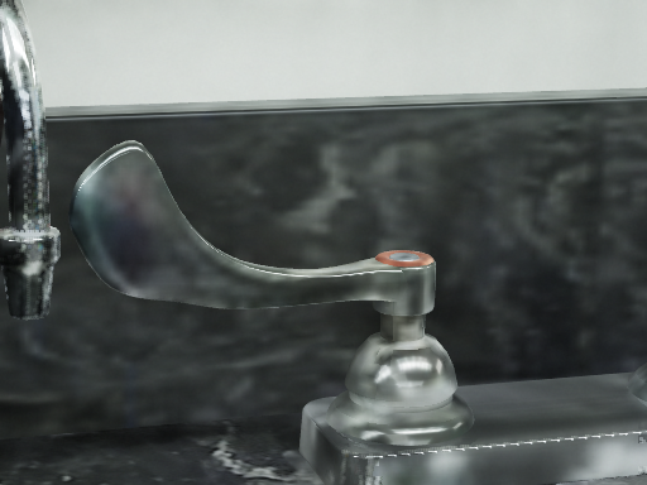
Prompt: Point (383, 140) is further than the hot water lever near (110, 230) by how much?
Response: 9.9 centimetres

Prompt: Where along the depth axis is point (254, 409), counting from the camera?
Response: 57.9 centimetres

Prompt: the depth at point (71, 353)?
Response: 55.6 centimetres

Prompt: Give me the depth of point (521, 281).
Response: 59.7 centimetres

